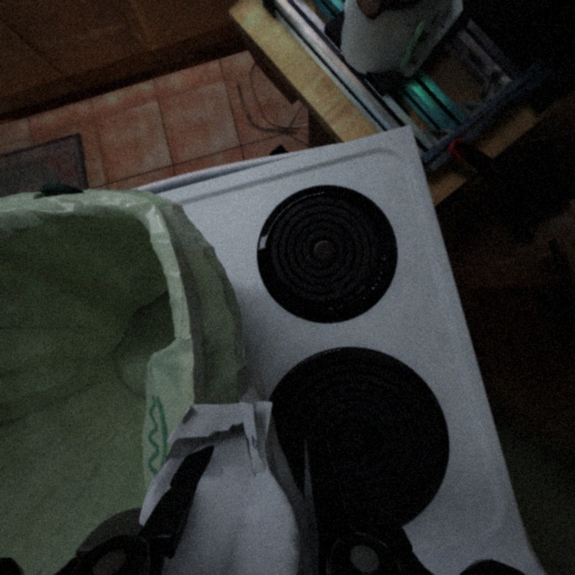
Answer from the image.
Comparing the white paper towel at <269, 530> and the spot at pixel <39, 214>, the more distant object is the spot at pixel <39, 214>.
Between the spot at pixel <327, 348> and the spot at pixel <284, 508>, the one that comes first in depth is the spot at pixel <284, 508>.
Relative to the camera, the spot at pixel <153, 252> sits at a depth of 244 millimetres.
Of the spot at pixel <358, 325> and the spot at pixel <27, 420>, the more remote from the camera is the spot at pixel <358, 325>.
